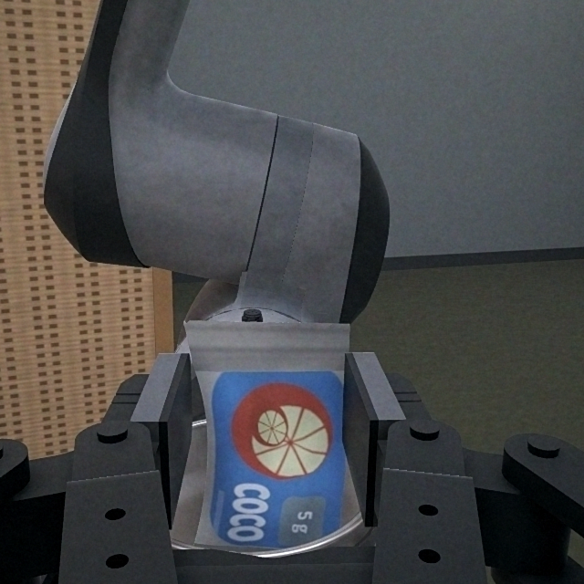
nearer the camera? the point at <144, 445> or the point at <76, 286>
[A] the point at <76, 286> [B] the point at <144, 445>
B
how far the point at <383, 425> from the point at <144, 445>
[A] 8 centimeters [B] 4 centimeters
B
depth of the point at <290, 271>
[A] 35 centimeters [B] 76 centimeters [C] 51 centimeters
A
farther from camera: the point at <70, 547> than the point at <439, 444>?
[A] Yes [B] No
B
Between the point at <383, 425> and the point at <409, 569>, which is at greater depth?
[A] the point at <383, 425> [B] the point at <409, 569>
A
